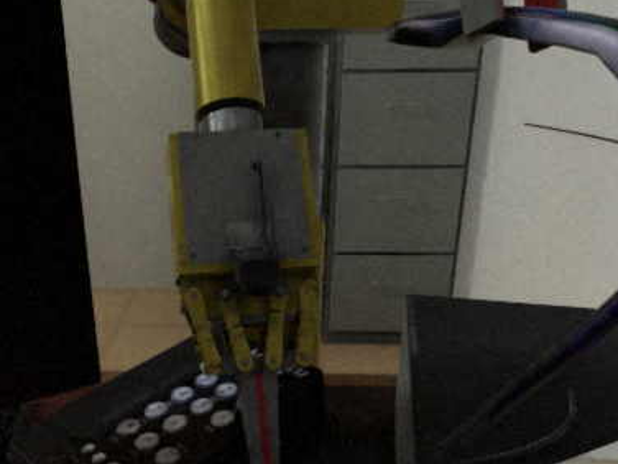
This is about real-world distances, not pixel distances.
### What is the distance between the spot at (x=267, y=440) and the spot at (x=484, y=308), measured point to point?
18 centimetres.

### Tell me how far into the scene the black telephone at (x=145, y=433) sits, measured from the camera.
37 centimetres.

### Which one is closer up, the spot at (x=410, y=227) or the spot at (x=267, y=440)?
The spot at (x=267, y=440).

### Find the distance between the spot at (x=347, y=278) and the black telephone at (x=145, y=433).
190 centimetres.

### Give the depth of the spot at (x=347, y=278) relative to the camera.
226 centimetres.

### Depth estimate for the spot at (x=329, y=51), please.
206 centimetres.

